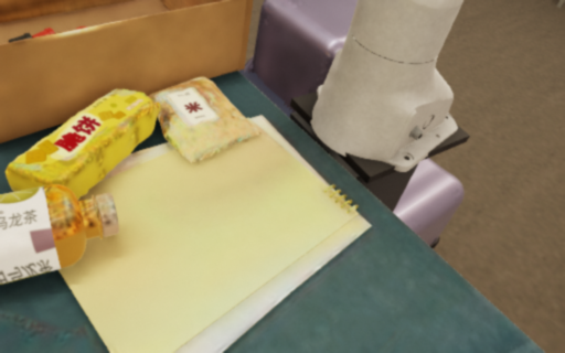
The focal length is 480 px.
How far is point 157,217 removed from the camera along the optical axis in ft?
1.628

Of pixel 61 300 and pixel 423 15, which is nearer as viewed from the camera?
pixel 61 300

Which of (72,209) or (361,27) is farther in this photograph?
(361,27)

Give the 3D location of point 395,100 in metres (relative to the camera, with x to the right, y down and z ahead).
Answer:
(0.134, -0.089, 0.567)

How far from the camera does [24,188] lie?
1.502ft

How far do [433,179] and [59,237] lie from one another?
0.950m

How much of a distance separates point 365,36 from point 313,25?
0.293 metres

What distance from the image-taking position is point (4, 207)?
0.401 meters

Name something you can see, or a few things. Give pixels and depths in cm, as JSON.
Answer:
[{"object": "snack bag", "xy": [187, 122], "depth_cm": 58.0}, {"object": "yellow snack packet", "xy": [67, 158], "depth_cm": 46.8}, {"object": "amber drink bottle", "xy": [61, 223], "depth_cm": 40.2}]

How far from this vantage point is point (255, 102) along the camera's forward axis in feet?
2.214

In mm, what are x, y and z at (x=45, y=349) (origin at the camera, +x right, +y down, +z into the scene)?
(-192, 140, 390)

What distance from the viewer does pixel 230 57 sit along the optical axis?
693mm

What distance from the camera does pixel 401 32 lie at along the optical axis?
1.671ft

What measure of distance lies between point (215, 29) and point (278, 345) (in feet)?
1.369

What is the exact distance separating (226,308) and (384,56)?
0.317m

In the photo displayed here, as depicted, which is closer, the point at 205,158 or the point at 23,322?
the point at 23,322

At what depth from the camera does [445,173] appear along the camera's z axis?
1193 mm

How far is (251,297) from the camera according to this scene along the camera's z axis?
45.4 cm
